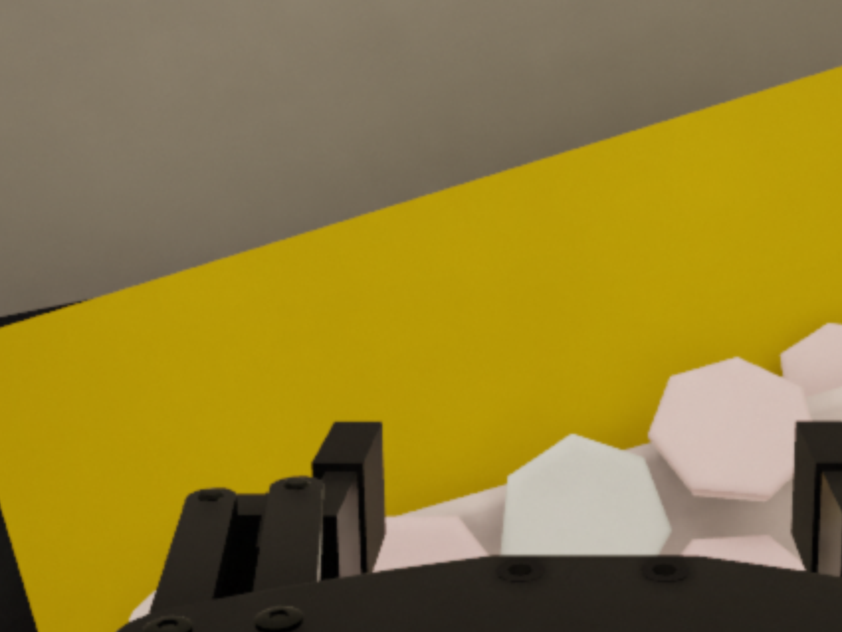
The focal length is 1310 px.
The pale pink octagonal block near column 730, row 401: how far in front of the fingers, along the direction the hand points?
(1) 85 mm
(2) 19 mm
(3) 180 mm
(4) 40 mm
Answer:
3
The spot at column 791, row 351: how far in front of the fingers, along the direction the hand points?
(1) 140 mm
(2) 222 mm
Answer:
2
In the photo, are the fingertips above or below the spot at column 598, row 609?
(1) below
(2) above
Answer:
2
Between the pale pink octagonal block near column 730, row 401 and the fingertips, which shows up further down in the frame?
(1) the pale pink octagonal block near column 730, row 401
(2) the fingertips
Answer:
2
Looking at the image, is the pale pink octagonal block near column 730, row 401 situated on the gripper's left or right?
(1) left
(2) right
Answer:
2
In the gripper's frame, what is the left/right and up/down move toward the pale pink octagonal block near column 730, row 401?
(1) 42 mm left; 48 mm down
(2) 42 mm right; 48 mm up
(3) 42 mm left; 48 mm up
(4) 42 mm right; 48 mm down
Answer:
4
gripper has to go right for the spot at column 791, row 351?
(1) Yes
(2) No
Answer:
1
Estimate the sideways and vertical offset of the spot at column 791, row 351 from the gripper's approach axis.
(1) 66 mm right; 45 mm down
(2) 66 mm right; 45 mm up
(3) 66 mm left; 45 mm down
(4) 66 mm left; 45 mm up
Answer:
1
